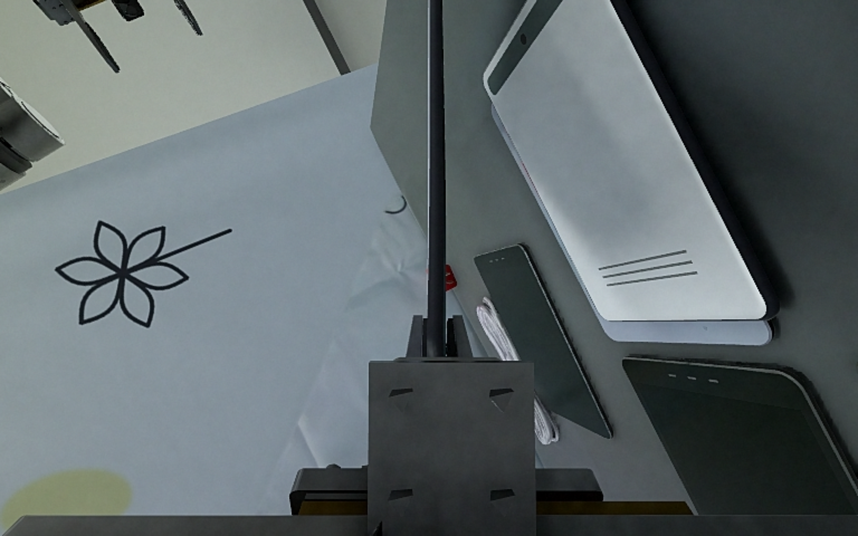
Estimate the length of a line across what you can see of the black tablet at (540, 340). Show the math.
Real size ≈ 20.3 cm
Edges: (498, 249), (581, 426)
Size in the image = √((581 − 498)² + (426 − 249)²) = 195 px
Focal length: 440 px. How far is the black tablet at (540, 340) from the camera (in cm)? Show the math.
Depth = focal length × real size / size in the image = 440 × 20.3 / 195 = 45.8 cm
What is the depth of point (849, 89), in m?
0.15
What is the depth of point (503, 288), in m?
0.48
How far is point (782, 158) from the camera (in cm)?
17.5
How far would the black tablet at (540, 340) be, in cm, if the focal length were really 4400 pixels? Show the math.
Depth = focal length × real size / size in the image = 4400 × 20.3 / 195 = 458.1 cm
